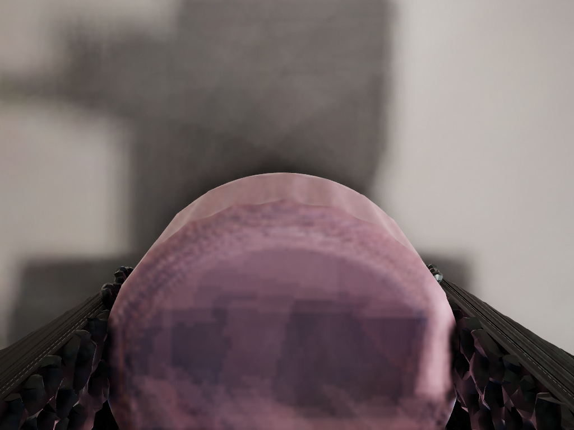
Please tell me the depth of the spot at <354, 372> as seen from the camera. [cm] Number only.
7.2
The spot at <119, 399> — depth? [cm] Number only.
7.3
The spot at <24, 186> or the spot at <146, 413>: which one is nearer the camera?
spot at <146, 413>
whether the spot at <136, 198> is farther from the viewer than the spot at <362, 346>
Write 1 for yes and 0 for no.
1
